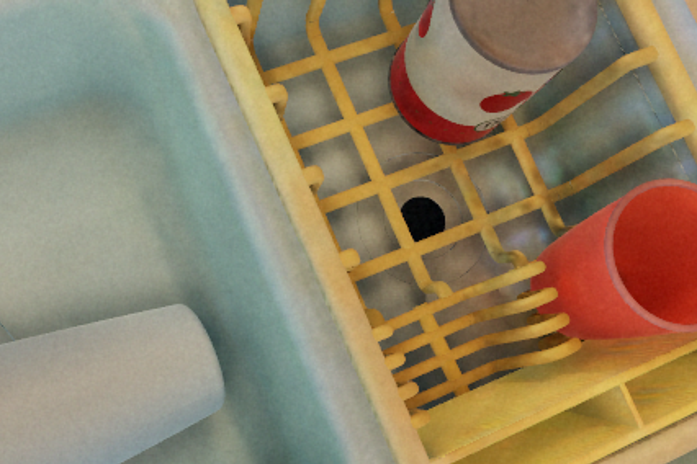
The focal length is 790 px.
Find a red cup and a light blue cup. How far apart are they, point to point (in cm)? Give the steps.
Red cup: at (637, 276), depth ≈ 25.9 cm
Light blue cup: at (131, 363), depth ≈ 22.0 cm
Difference in the image plane ≈ 16.0 cm
Depth difference = 25.9 − 22.0 = 3.9 cm
Distance = √(difference in the image plane² + depth difference²) = √(16.0² + 3.9²) = 16.5 cm
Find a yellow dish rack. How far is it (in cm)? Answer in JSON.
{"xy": [473, 456], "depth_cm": 24.1}
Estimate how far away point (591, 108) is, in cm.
27.2
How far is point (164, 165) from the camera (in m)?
0.265
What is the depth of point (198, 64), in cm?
22.1
